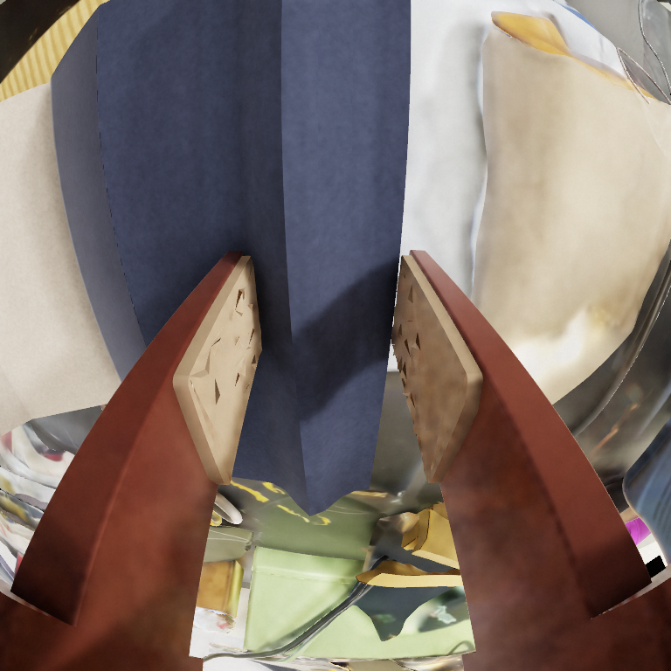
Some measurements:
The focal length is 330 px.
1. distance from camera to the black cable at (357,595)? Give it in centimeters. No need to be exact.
21
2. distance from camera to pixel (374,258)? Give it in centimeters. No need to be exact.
7
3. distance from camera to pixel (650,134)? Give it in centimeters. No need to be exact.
7
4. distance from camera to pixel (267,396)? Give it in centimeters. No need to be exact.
9
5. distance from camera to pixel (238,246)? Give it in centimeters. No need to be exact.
7
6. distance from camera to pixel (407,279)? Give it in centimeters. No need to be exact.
6
